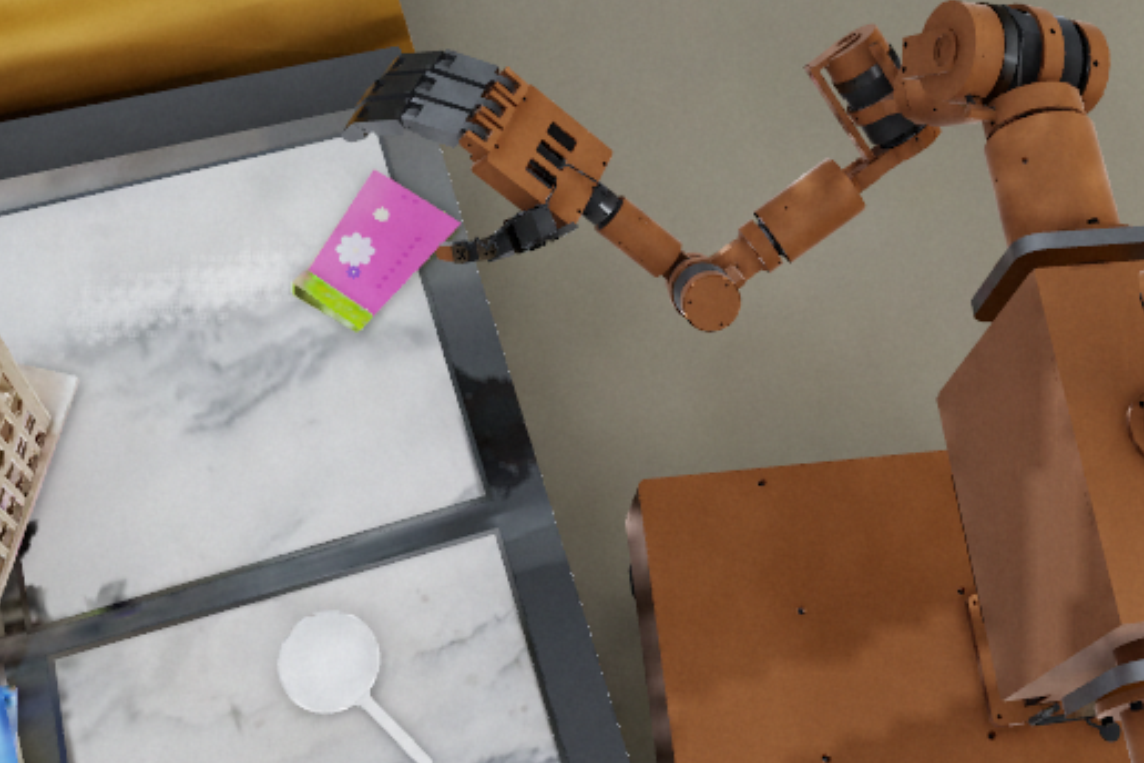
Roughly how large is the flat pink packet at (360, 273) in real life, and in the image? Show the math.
Physical size ≈ 20.8 cm
Opposite edges: (329, 317), (418, 195)
Apparent size = √((418 − 329)² + (317 − 195)²) = 151 px
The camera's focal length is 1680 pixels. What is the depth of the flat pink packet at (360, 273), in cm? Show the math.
Depth = focal length × physical size / apparent size = 1680 × 20.8 / 151 = 231.4 cm
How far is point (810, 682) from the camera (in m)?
2.122
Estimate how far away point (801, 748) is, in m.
2.085
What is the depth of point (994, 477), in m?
1.489
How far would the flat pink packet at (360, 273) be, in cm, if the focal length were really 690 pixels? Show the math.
Depth = focal length × physical size / apparent size = 690 × 20.8 / 151 = 95.0 cm
